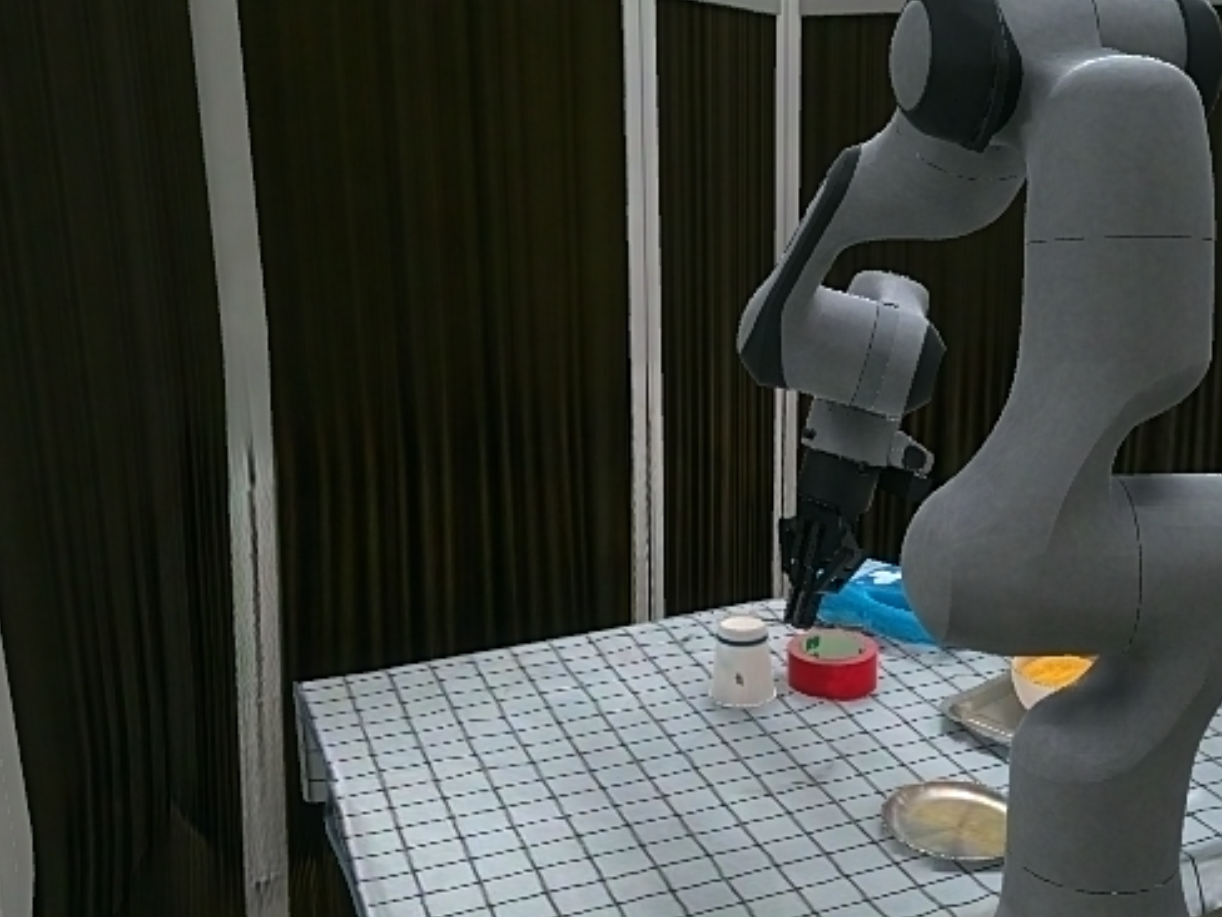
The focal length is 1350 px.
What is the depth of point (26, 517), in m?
1.295
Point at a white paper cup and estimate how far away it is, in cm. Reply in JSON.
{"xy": [734, 635], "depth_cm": 141.4}
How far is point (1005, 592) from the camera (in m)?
0.772
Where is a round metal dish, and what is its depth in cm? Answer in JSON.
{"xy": [977, 808], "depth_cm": 121.8}
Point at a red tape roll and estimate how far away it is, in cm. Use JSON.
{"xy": [807, 660], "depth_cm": 143.9}
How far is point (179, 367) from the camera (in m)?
1.539
